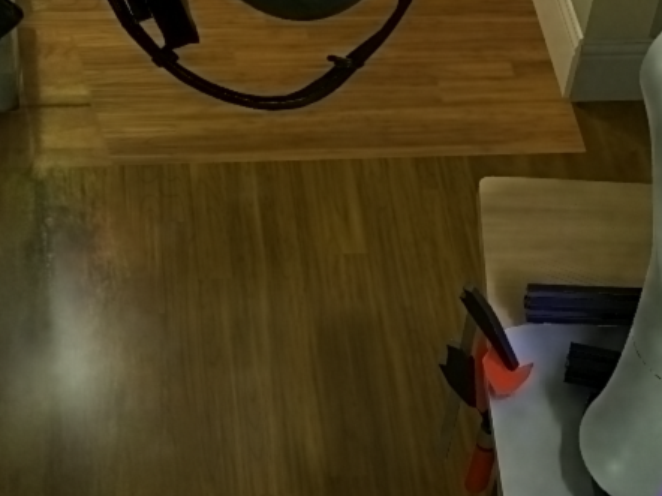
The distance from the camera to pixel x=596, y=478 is 1.3 m.
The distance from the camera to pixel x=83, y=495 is 2.3 m.
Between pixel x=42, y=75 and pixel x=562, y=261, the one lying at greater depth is pixel x=42, y=75.
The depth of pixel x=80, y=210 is 2.7 m.
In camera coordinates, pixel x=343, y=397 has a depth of 2.4 m.
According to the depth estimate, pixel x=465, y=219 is 2.7 m from the camera.
